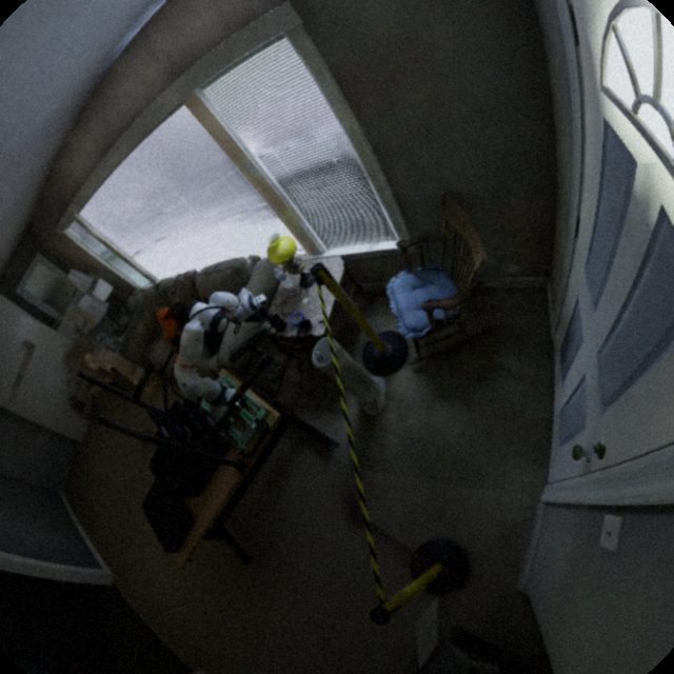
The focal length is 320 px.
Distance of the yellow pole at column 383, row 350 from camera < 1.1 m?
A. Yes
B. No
B. No
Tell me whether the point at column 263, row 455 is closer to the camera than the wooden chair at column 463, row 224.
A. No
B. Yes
A. No
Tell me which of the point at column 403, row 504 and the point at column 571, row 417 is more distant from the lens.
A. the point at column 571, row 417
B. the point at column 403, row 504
B. the point at column 403, row 504
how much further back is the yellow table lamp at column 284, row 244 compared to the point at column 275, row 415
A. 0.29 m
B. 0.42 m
A. 0.29 m
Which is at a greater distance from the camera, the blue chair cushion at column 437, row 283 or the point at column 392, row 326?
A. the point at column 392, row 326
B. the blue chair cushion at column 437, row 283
A. the point at column 392, row 326
